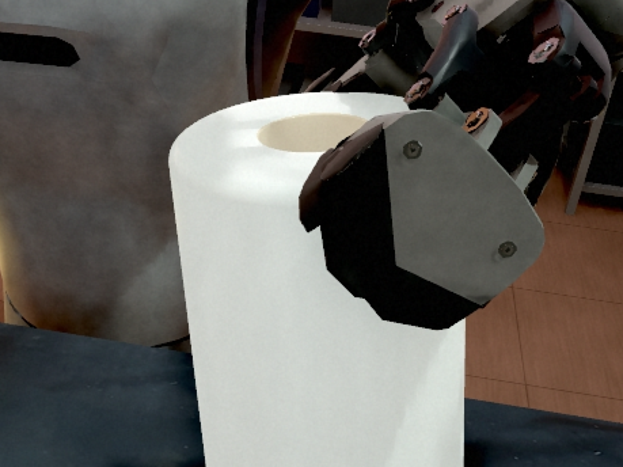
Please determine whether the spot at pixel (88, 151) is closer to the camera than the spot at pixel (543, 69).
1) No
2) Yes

1

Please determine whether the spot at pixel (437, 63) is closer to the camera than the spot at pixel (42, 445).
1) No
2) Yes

2

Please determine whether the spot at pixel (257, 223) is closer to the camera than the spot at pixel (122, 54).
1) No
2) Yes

2

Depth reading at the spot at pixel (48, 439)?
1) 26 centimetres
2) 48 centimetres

2

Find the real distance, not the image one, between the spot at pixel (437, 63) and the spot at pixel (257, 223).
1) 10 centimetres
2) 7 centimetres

2

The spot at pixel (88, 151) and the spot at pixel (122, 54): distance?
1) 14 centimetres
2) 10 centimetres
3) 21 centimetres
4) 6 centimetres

2

